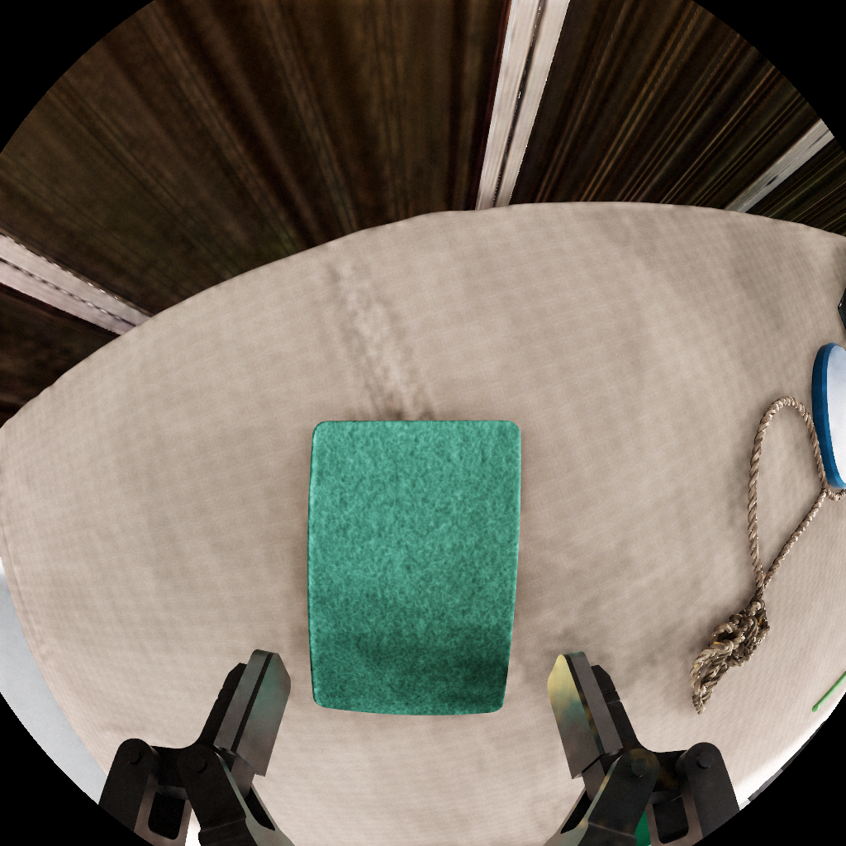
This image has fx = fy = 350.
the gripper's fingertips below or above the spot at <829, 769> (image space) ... Above.
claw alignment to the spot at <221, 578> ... 8.0cm left and 0.5cm up.
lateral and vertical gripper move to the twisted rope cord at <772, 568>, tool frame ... 19.7cm right and 1.0cm down.
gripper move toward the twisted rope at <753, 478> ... 16.3cm right, 4.1cm up and 3.5cm forward.
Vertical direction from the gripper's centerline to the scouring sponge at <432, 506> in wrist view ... Up.
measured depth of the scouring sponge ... 9.0cm.
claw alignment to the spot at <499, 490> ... 2.2cm right and 5.6cm up.
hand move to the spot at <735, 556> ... 15.8cm right, 0.2cm up and 2.5cm forward.
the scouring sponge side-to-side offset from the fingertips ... 0.4cm right.
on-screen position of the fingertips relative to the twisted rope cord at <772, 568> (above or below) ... Below.
